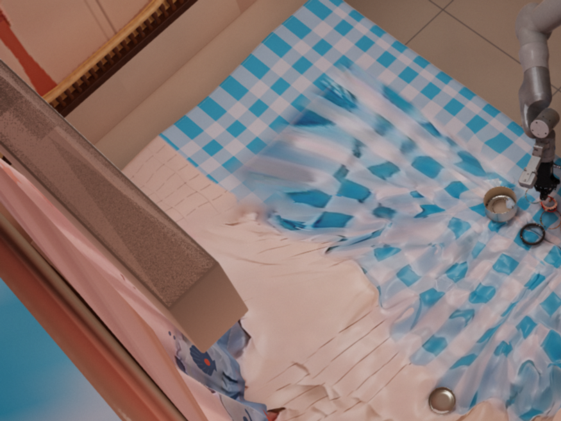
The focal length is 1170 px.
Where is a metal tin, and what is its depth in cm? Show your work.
Pixel: (493, 192)
Edges: (500, 186), (500, 221)
Size in pixels = 221 - 186 = 35 px
Physical size ≈ 11.3 cm
Depth = focal length · physical size / size in pixels = 1170 · 11.3 / 35 = 377.7 cm
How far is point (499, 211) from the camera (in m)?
3.623
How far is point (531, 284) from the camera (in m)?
3.525
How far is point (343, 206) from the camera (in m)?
3.764
